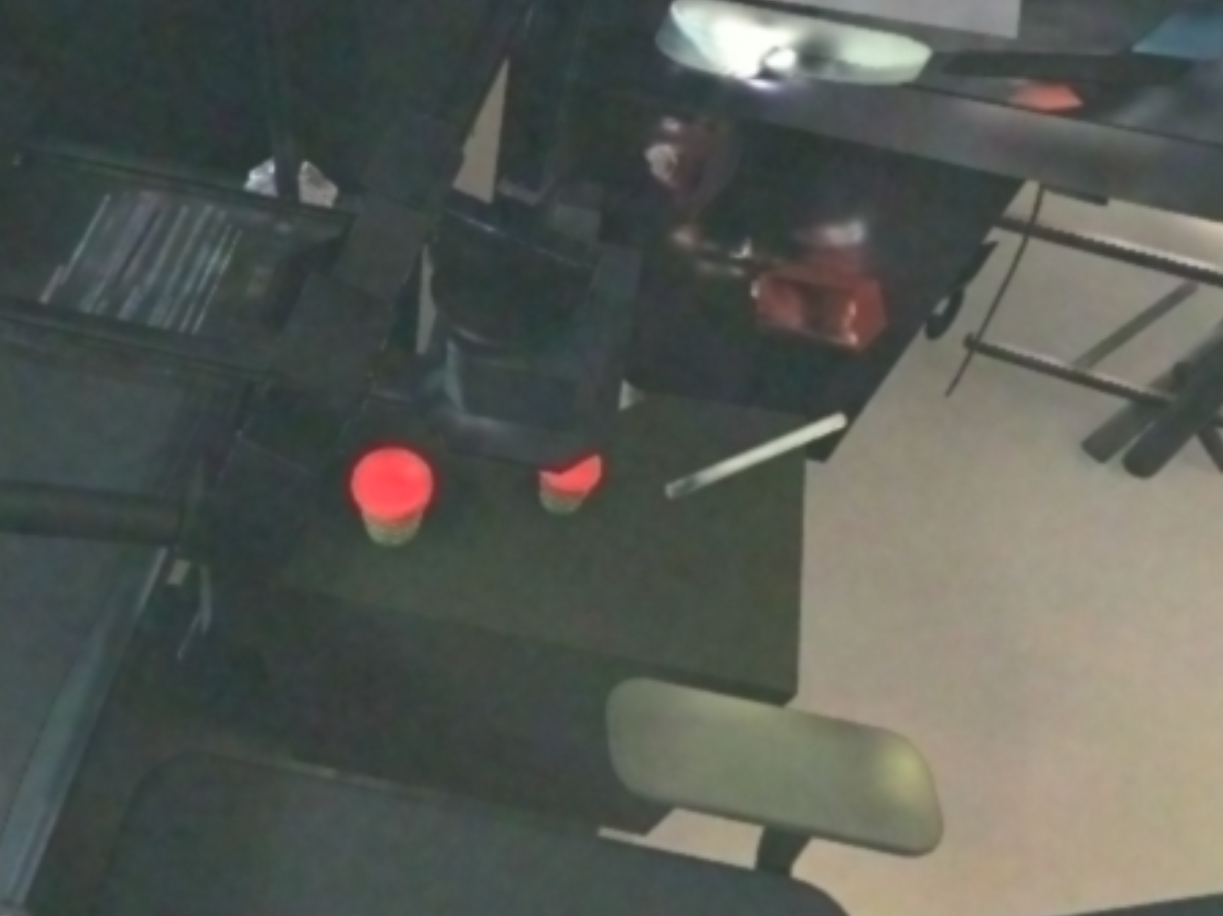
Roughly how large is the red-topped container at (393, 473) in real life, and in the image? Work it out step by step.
Physical span ≈ 8.3 cm
Opposite edges: (379, 450), (412, 537)
Apparent span = √((412 − 379)² + (537 − 450)²) = 93 px
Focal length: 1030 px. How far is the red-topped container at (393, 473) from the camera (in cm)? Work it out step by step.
Distance from the camera = focal length × physical span / apparent span = 1030 × 8.3 / 93 = 91.9 cm
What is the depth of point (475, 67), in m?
0.440
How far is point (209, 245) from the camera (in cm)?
83.5
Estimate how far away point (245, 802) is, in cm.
78.1
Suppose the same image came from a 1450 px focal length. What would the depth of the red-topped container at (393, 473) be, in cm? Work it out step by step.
Distance from the camera = focal length × physical span / apparent span = 1450 × 8.3 / 93 = 129.4 cm
